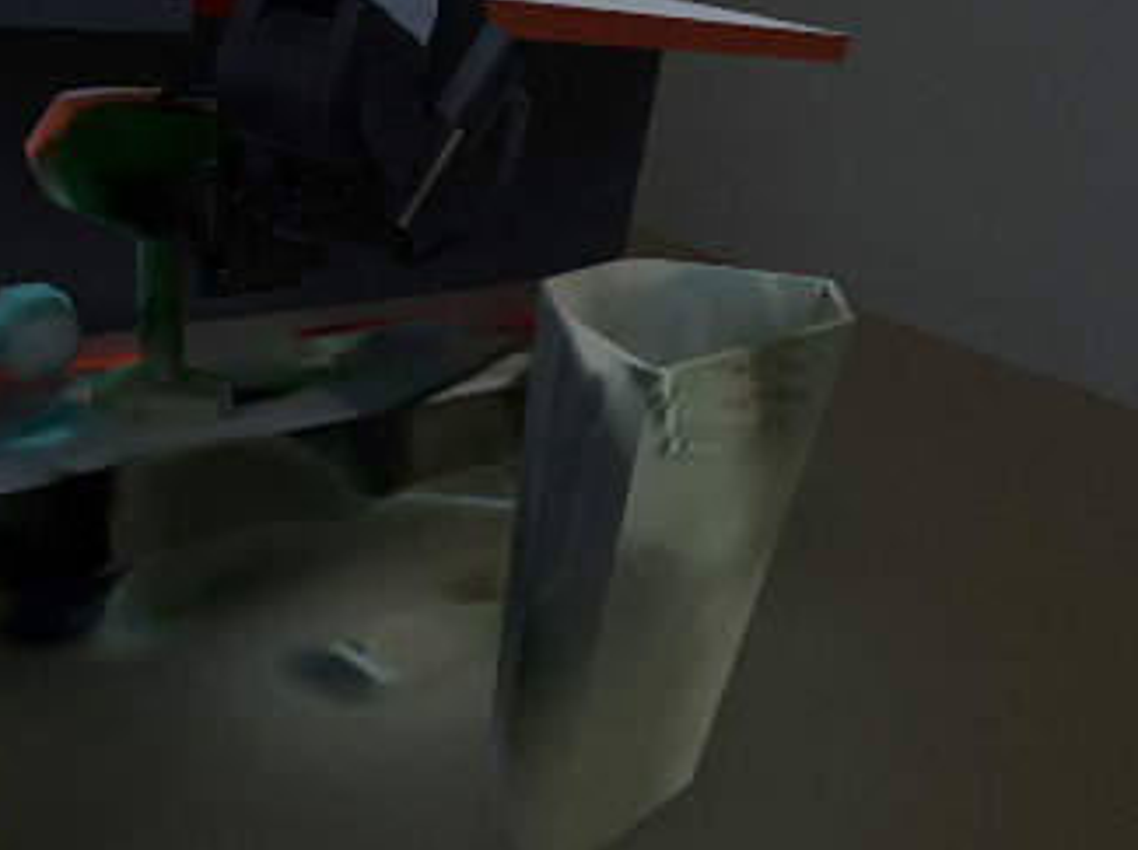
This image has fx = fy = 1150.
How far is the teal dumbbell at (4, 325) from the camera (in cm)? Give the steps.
Real span ≈ 6.3 cm
Edge pixels: (0, 287), (9, 370)
Span in the image = √((9 - 0)² + (370 - 287)²) = 83 px
Distance = focal length · real span / span in the image = 1150 · 6.3 / 83 = 87.3 cm
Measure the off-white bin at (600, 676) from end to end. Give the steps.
Real span ≈ 31.6 cm
Edge pixels: (637, 821), (700, 266)
Span in the image = √((700 - 637)² + (821 - 266)²) = 559 px
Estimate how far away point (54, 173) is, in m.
0.646
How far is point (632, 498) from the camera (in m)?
0.486
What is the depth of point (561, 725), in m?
0.567
